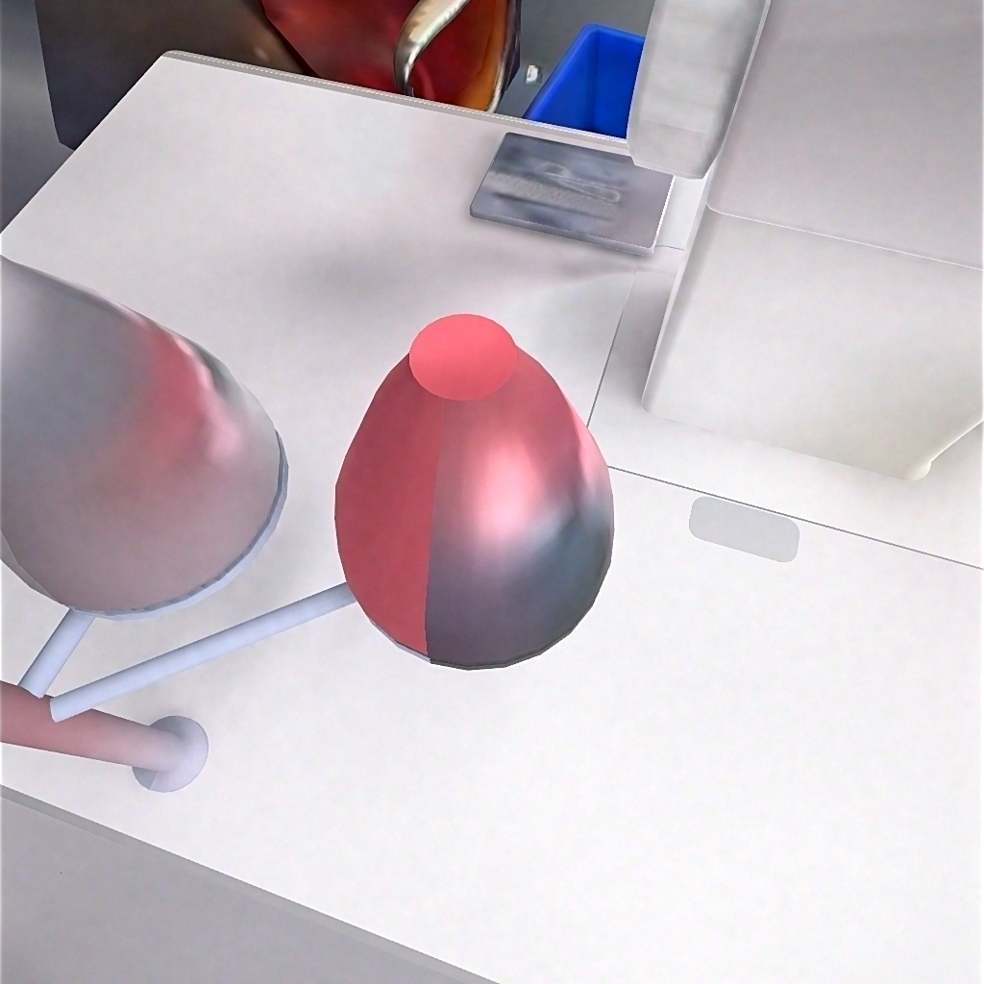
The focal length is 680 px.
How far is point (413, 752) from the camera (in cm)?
30.5
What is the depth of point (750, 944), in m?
0.27
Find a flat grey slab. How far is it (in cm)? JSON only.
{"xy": [627, 194], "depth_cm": 45.7}
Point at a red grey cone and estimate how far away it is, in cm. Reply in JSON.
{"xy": [509, 526], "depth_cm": 16.3}
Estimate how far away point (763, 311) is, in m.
0.30
